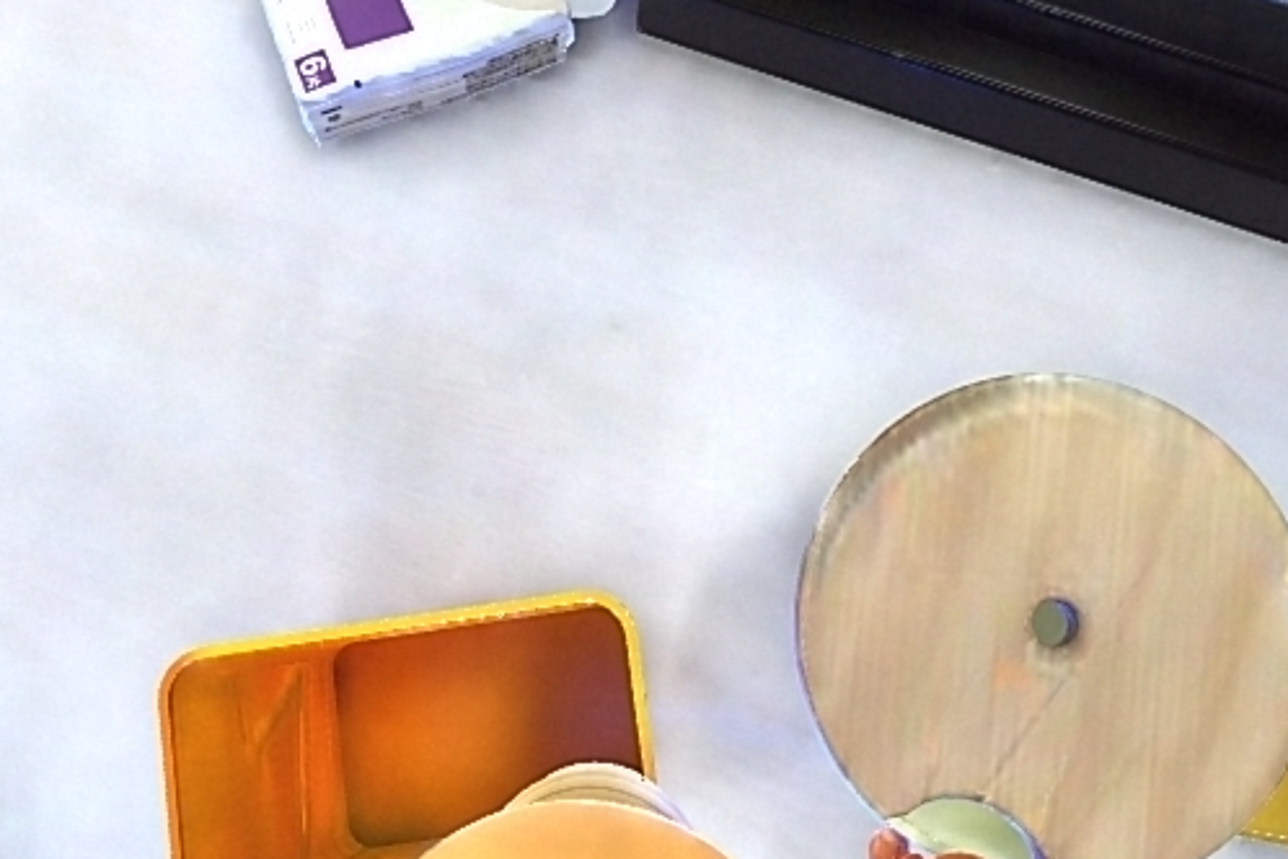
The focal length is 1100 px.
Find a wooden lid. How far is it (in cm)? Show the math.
Position in the image: (929, 686)
Endpoints: (981, 804), (1160, 398)
Size in pixels = √((1160 - 981)² + (804 - 398)²) = 444 px
True size ≈ 9.1 cm
Distance from the camera = focal length · true size / size in pixels = 1100 · 9.1 / 444 = 22.5 cm
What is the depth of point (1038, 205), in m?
0.315
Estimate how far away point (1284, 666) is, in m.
0.222
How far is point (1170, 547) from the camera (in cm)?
22.5
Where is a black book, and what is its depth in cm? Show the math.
Position in the image: (748, 24)
Endpoints: (1107, 185), (1140, 84)
Size in pixels = √((1140 - 1107)² + (185 - 84)²) = 106 px
True size ≈ 3.0 cm
Distance from the camera = focal length · true size / size in pixels = 1100 · 3.0 / 106 = 31.1 cm
